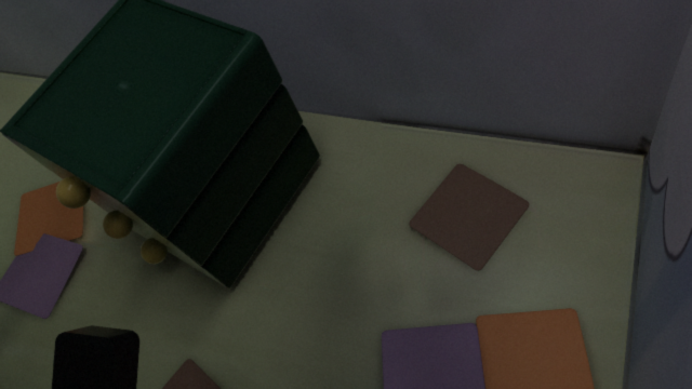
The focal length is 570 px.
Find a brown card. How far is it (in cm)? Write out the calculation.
Location: (454, 206)
Opposite edges: (434, 190), (504, 237)
Size in the image = sqrt((504 - 434)**2 + (237 - 190)**2) = 84 px
Physical size ~ 9.5 cm
Depth = focal length * physical size / size in the image = 570 * 9.5 / 84 = 64.5 cm
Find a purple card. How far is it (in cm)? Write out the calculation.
Location: (36, 273)
Opposite edges: (19, 308), (55, 236)
Size in the image = sqrt((55 - 19)**2 + (308 - 236)**2) = 80 px
Physical size ~ 9.8 cm
Depth = focal length * physical size / size in the image = 570 * 9.8 / 80 = 69.8 cm
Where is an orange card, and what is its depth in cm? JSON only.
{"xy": [39, 216], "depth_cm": 77.5}
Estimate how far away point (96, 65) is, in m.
0.558
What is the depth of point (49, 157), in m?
0.512
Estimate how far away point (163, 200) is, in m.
0.502
